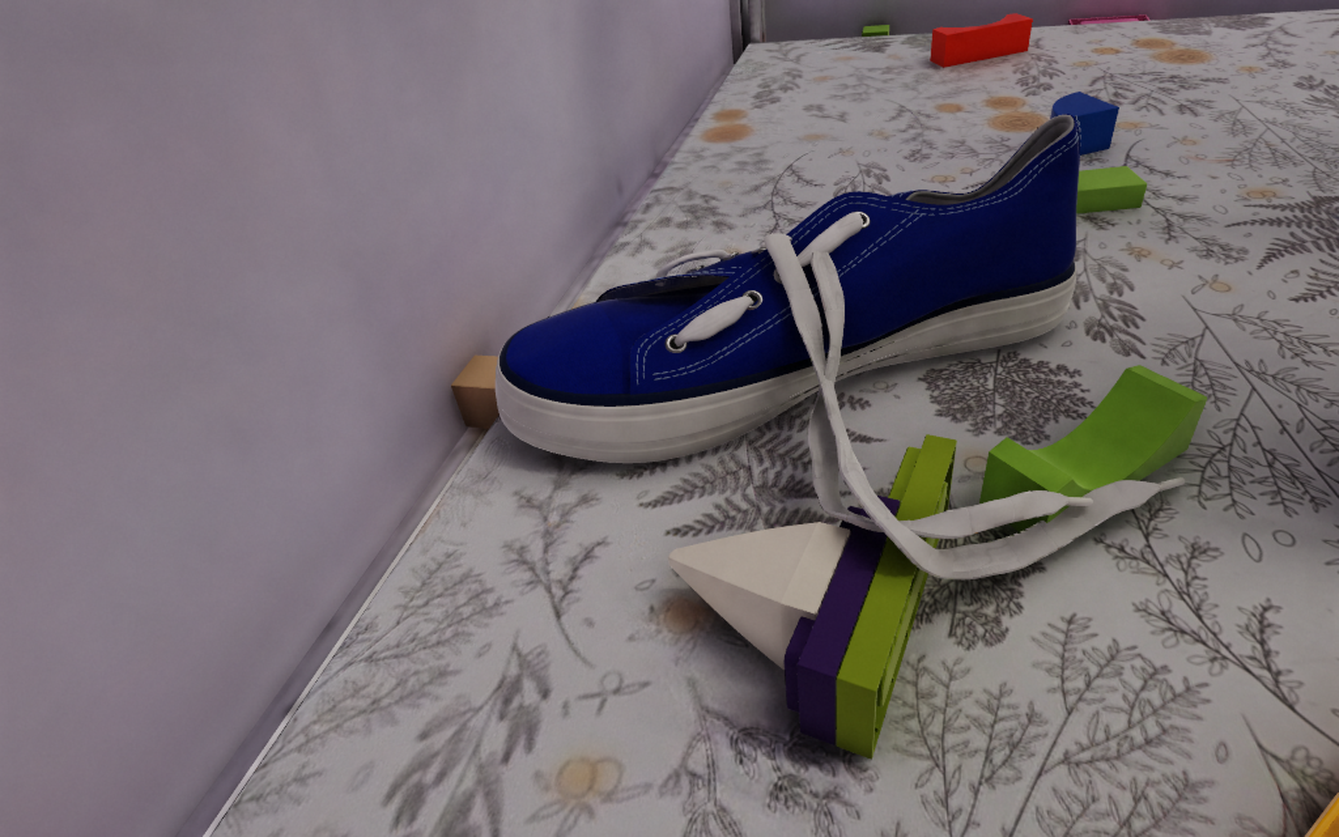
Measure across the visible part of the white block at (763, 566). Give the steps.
Physical span ≈ 3.6 cm
Edges: (722, 617), (799, 524)
Span in pixels = sqrt((799 - 722)^2 + (617 - 524)^2) = 121 px
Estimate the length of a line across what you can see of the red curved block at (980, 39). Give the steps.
Physical span ≈ 8.0 cm
Edges: (931, 49), (1031, 30)
Span in pixels = sqrt((1031 - 931)^2 + (49 - 30)^2) = 102 px
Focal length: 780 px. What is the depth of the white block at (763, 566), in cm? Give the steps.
Depth = focal length * physical span / span in pixels = 780 * 3.6 / 121 = 23.2 cm
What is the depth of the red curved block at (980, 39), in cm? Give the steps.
Depth = focal length * physical span / span in pixels = 780 * 8.0 / 102 = 61.2 cm
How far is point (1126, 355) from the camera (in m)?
0.321
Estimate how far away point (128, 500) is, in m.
0.206
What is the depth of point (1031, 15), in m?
0.726
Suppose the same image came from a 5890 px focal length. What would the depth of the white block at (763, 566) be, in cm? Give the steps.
Depth = focal length * physical span / span in pixels = 5890 * 3.6 / 121 = 175.2 cm
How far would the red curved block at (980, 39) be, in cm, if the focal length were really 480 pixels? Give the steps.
Depth = focal length * physical span / span in pixels = 480 * 8.0 / 102 = 37.6 cm
